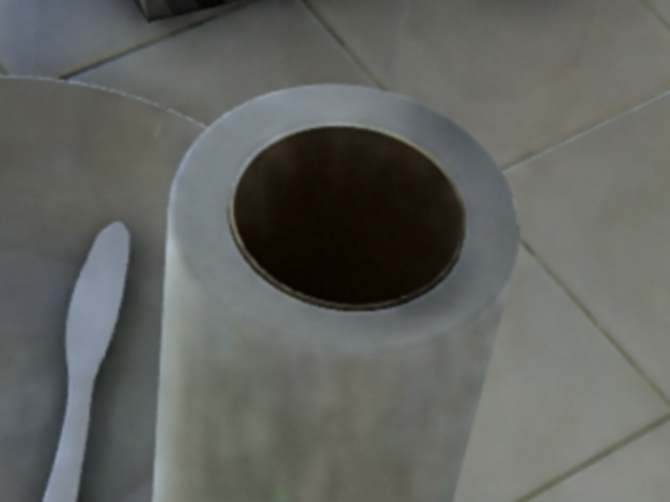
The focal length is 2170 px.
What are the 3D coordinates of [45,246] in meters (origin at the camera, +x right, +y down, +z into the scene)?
(-0.093, -0.001, 0.708)

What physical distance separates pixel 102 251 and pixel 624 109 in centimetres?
20.2

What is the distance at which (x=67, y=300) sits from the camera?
0.696m

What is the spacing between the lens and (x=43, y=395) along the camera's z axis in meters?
0.673

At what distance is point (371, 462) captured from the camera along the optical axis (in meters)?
0.383

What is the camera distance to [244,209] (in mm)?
388

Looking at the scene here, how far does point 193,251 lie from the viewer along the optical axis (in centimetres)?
36.6

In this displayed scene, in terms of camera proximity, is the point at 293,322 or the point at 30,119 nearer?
the point at 293,322

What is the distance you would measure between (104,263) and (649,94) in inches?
8.54

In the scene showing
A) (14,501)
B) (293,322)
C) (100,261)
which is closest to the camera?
(293,322)

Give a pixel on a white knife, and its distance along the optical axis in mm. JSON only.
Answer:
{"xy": [90, 345], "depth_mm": 673}

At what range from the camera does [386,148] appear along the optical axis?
0.389m

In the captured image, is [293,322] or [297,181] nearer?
[293,322]

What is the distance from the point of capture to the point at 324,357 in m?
0.357

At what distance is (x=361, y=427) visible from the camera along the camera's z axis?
1.224ft

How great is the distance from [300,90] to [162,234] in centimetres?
32.4

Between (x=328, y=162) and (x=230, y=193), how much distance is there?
2.6 cm

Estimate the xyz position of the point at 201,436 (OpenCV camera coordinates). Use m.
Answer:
(-0.024, 0.034, 0.391)
